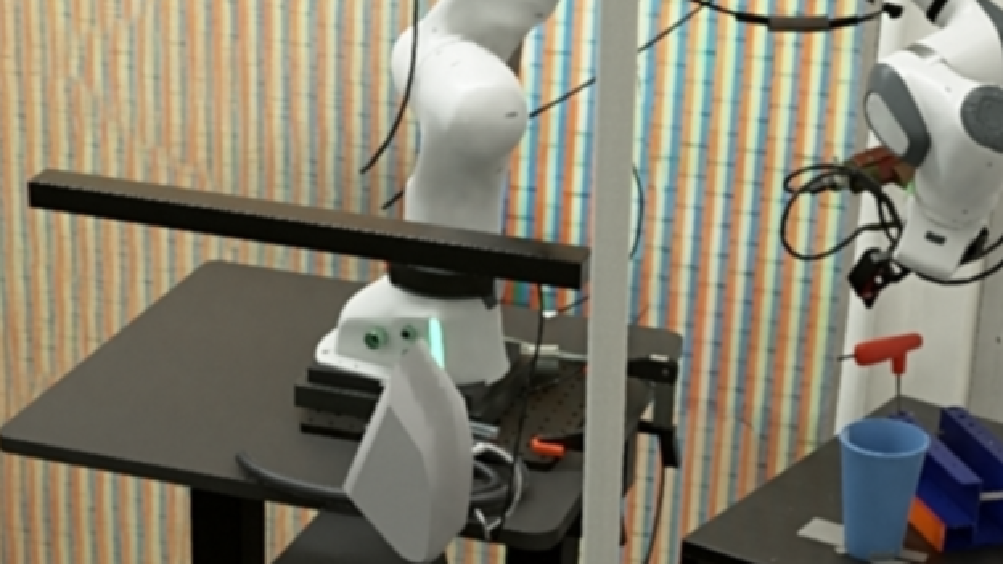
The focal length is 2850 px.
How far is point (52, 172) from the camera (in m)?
3.03
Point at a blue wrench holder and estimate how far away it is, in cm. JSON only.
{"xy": [982, 476], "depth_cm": 310.2}
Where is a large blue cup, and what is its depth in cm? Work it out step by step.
Pixel: (871, 513)
Edge pixels: (856, 557), (912, 425)
Size in pixels = √((912 - 856)² + (557 - 425)²) = 143 px
Real size ≈ 15.0 cm
Distance = focal length × real size / size in pixels = 2850 × 15.0 / 143 = 299.0 cm
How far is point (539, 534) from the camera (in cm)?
306.4
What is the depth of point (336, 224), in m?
2.89
